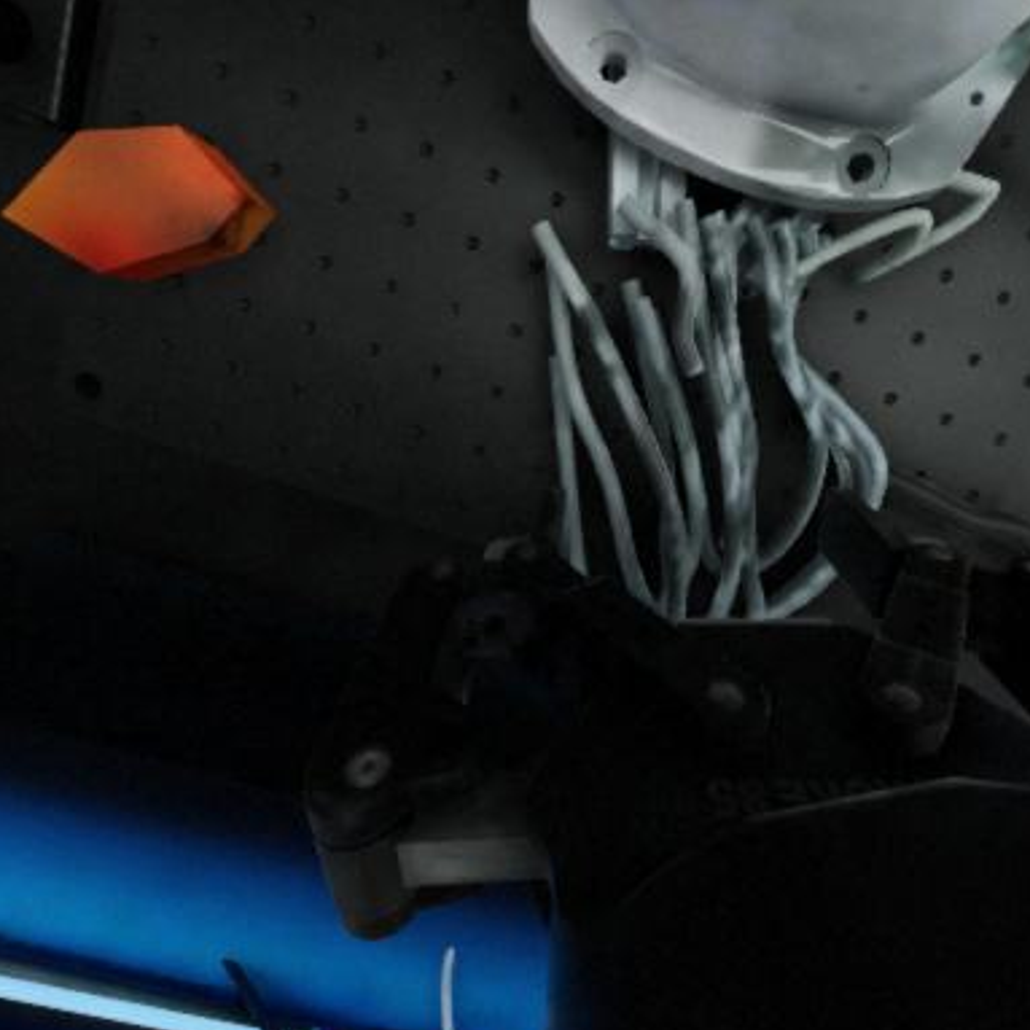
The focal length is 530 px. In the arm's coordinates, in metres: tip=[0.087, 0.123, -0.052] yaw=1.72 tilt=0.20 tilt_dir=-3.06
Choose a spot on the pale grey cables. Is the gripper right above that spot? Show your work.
Pale grey cables: at (826, 410)
Spot straight below the gripper: (671, 481)
Offset right in the picture ≈ 0.054 m
Offset up in the picture ≈ 0.028 m
Picture right, in the arm's axes = (cos(yaw), sin(yaw)) = (cos(1.72), sin(1.72)) = (-0.149, 0.989)
Picture up, in the arm's axes = (-sin(yaw), cos(yaw)) = (-0.989, -0.149)
Move = offset right × picture right + offset up × picture up = 0.054 × (-0.149, 0.989) + 0.028 × (-0.989, -0.149) = (-0.036, 0.049) m
Goal = tip + move = (0.087, 0.123) + (-0.036, 0.049) = (0.051, 0.172) m
Distance to move = √((-0.036)² + 0.049²) = 0.061 m
Lined up (within 0.02 m)? 0.061 ≥ 0.02, so no
